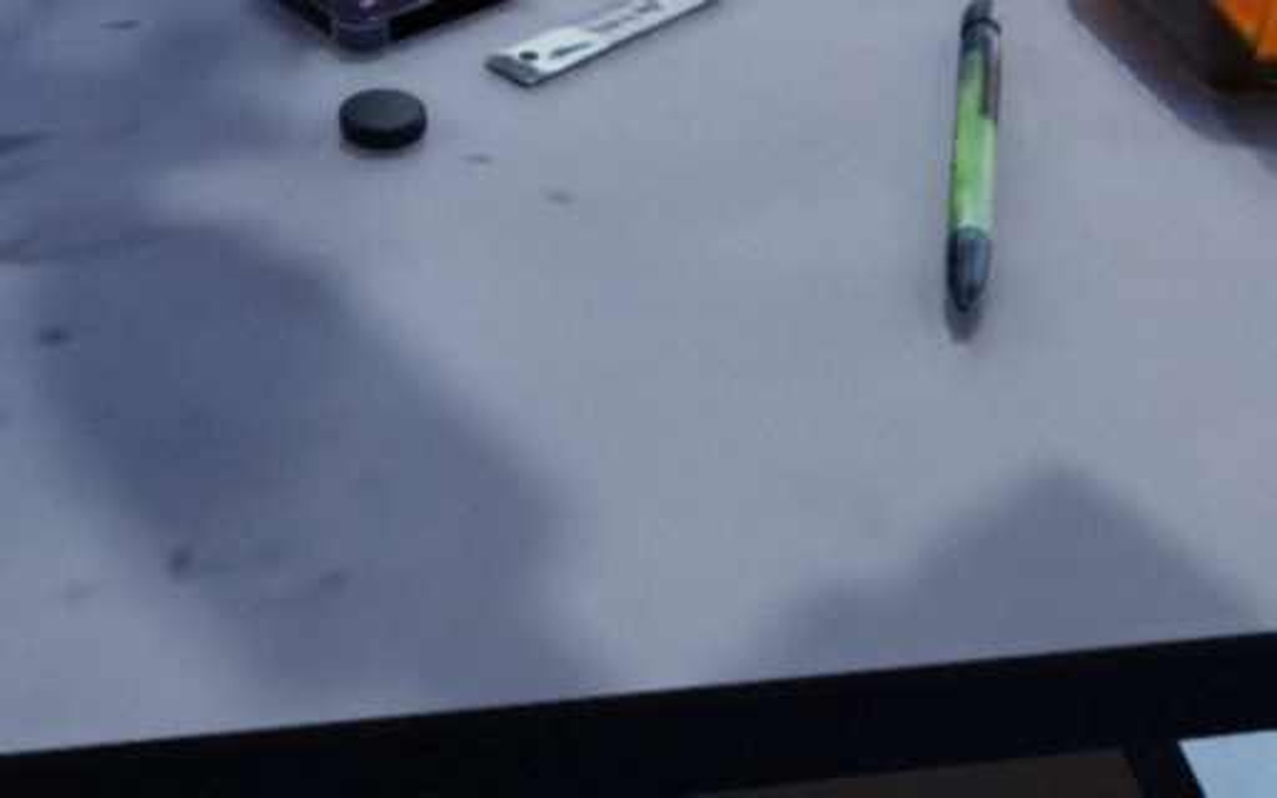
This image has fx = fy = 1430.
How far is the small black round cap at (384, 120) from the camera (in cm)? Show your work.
Physical span: about 2.3 cm
Edges: (339, 120), (426, 120)
Span in the image = 426 - 339 = 87 px
Distance from the camera = focal length * physical span / span in the image = 1430 * 2.3 / 87 = 37.8 cm
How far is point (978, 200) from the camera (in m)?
0.353
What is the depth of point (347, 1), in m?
0.425
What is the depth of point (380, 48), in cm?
42.1
